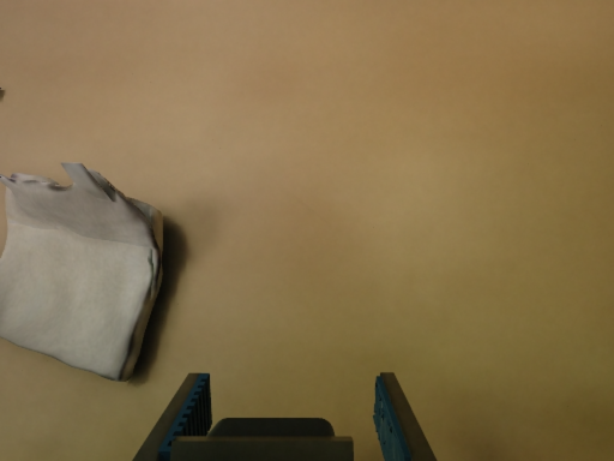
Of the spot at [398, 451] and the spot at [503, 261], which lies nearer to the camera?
That would be the spot at [398, 451].
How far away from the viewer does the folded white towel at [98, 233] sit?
Approximately 0.259 m.
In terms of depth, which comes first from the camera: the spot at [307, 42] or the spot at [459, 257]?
The spot at [459, 257] is the nearer one.
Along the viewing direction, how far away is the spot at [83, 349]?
Looks like 0.253 m.
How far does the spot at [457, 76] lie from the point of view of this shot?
That's 0.266 m.
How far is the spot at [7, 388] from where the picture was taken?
I'd say 0.276 m.
